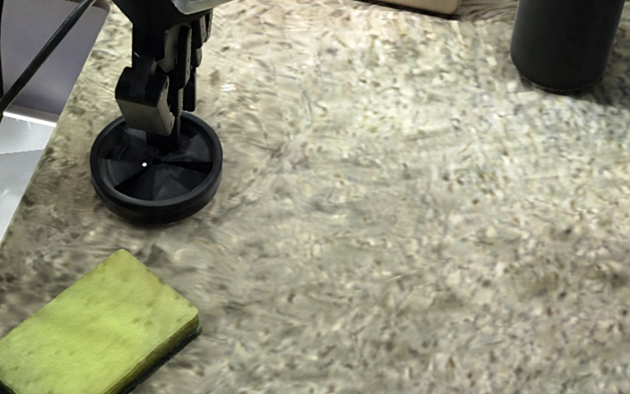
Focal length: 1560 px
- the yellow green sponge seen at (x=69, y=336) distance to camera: 92.2 centimeters
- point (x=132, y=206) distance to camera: 98.5 centimeters
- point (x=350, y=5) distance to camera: 113.2 centimeters
